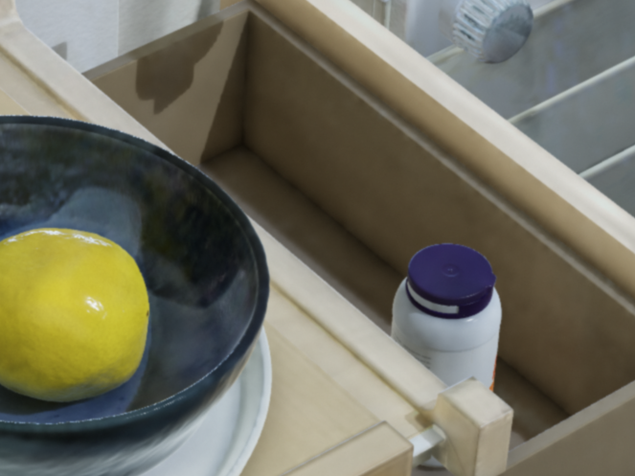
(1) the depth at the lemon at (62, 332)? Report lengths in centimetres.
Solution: The lemon at (62, 332) appears at a camera distance of 132 centimeters.
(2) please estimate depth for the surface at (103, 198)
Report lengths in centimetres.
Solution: The surface at (103, 198) has a depth from the camera of 141 centimeters.
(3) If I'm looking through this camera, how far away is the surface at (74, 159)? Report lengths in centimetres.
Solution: The range from the camera to the surface at (74, 159) is 140 centimeters.
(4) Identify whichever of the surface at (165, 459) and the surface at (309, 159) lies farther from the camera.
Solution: Comparing the surface at (165, 459) with the surface at (309, 159), the object at greater depth is the surface at (309, 159).
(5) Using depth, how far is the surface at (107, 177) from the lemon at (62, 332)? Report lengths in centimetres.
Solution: A string stretched from the surface at (107, 177) to the lemon at (62, 332) would measure 10 centimeters.
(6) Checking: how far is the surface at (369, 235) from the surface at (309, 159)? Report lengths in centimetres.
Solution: Measured in 3D, the distance from the surface at (369, 235) to the surface at (309, 159) is 5 centimeters.
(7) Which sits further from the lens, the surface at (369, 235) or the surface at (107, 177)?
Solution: In terms of distance to the camera, between the surface at (107, 177) and the surface at (369, 235) the larger belongs to the surface at (369, 235).
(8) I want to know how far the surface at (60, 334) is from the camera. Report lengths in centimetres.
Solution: The camera sees the surface at (60, 334) at a depth of 132 centimeters.
